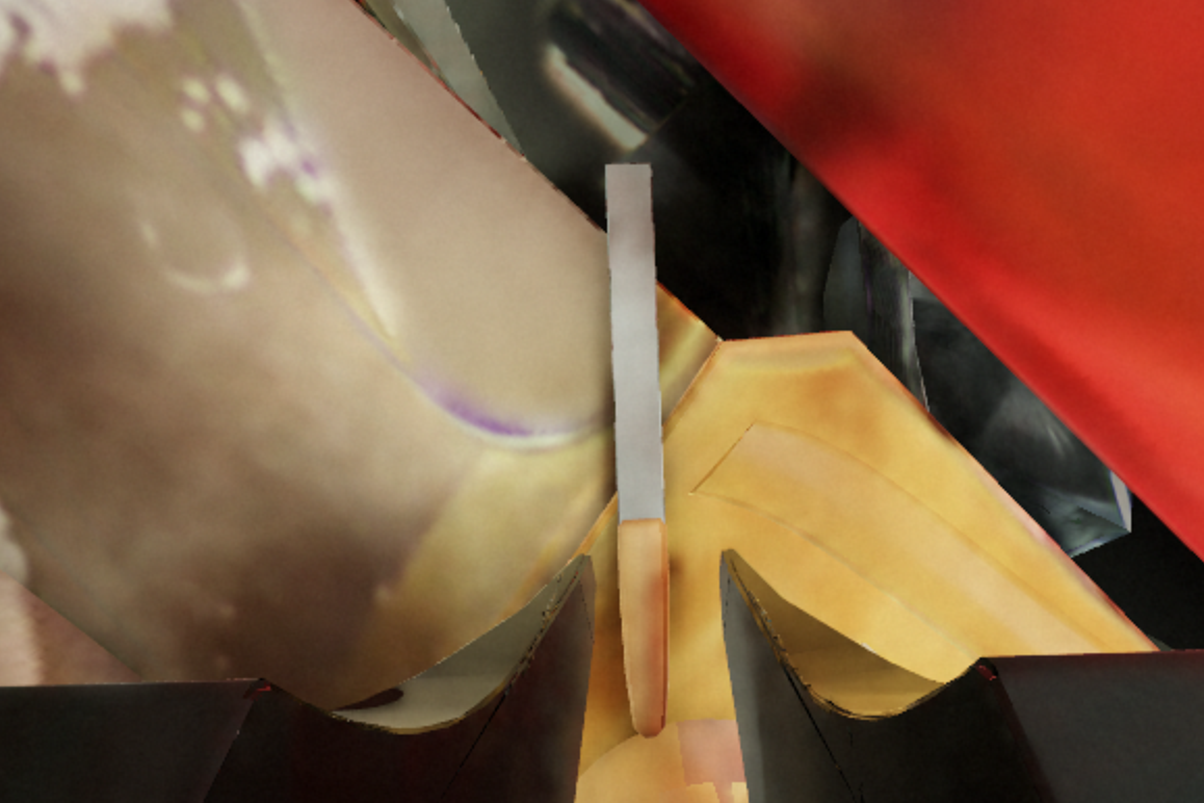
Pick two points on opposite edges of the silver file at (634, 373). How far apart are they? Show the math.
Physical size: about 14.1 cm
Edges: (626, 164), (650, 738)
Apparent size = sqrt((650 - 626)^2 + (738 - 164)^2) = 575 px
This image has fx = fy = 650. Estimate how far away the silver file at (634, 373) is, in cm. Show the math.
Distance from the camera = focal length * physical size / apparent size = 650 * 14.1 / 575 = 15.9 cm
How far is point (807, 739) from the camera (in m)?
0.07
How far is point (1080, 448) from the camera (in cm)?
73.1
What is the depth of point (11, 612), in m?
0.16
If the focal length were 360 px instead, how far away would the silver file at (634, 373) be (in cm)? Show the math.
Distance from the camera = focal length * physical size / apparent size = 360 * 14.1 / 575 = 8.8 cm
